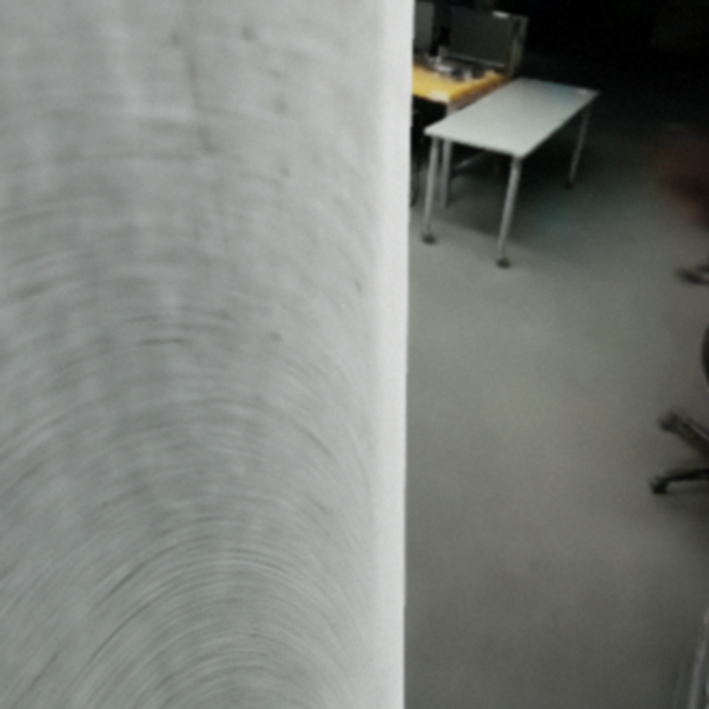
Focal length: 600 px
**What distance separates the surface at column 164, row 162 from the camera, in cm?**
~11.8 centimetres

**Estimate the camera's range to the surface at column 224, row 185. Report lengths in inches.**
~4.6 inches

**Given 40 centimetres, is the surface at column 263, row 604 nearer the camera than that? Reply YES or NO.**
YES

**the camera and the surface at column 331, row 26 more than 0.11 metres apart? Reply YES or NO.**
NO

